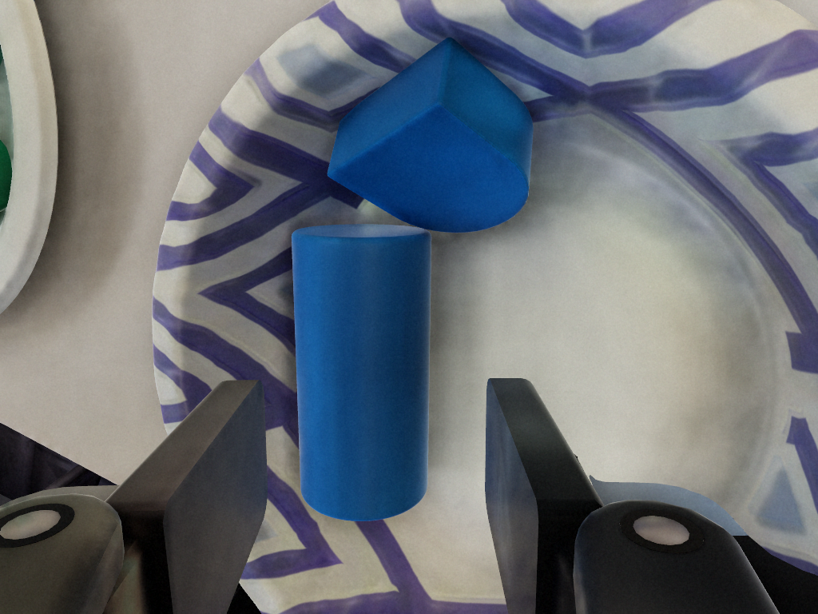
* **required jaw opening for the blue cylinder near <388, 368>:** 2.8 cm.
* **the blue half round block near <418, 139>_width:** 3.5 cm.
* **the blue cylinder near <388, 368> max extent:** 6.2 cm.
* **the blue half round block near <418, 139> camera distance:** 10.0 cm.
